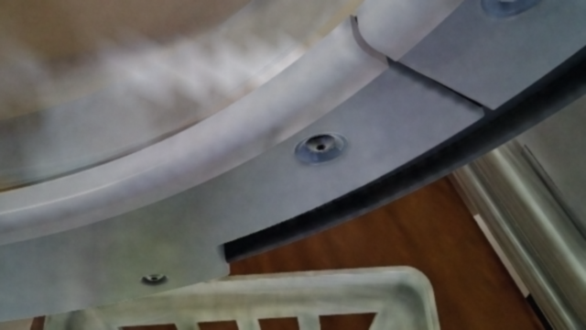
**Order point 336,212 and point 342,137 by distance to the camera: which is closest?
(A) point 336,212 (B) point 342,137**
(B)

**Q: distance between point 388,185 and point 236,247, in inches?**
1.3 inches.

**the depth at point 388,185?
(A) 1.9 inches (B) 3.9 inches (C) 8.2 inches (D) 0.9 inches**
(B)

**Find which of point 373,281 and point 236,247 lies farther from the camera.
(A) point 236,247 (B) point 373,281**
(B)

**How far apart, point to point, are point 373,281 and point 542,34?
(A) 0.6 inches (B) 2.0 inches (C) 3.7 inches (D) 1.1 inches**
(C)

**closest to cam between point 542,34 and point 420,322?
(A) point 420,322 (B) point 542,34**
(B)

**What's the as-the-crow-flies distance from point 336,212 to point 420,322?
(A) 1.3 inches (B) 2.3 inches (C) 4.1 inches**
(B)

